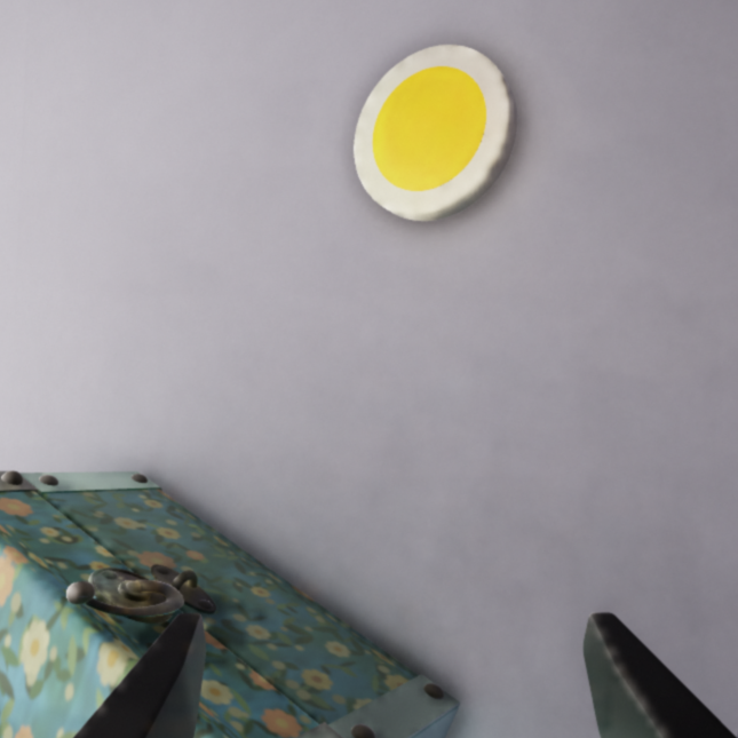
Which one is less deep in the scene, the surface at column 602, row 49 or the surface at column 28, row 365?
the surface at column 602, row 49
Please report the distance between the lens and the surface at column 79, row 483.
27 cm
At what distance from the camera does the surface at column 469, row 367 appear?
24 cm
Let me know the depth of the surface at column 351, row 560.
25 cm
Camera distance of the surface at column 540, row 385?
22 cm
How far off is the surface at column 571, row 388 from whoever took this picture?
22 cm
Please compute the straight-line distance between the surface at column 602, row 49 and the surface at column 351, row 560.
18 cm
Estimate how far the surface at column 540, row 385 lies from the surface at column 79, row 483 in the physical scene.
17 cm
